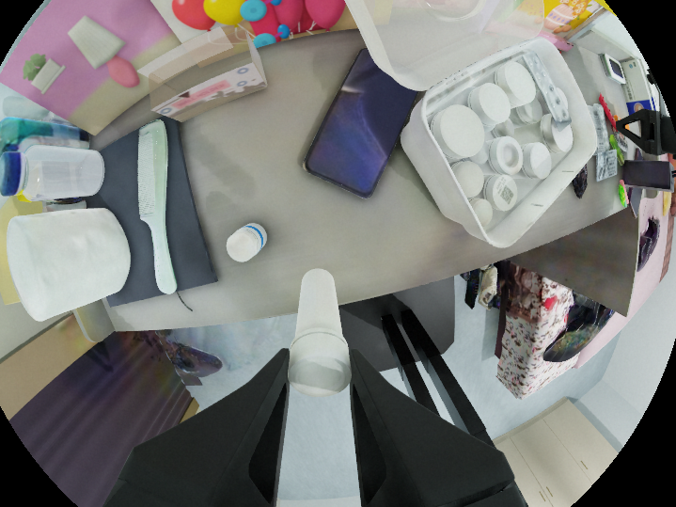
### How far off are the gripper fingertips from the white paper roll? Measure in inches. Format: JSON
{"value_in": 9.7}

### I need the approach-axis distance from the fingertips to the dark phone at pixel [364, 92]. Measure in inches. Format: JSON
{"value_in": 6.8}

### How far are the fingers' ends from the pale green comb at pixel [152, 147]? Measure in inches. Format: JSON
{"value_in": 10.8}

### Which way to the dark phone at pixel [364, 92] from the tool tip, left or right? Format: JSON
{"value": "right"}

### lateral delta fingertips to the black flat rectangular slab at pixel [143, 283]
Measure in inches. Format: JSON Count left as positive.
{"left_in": 9.0}

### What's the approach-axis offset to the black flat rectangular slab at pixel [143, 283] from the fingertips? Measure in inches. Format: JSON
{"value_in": 6.1}

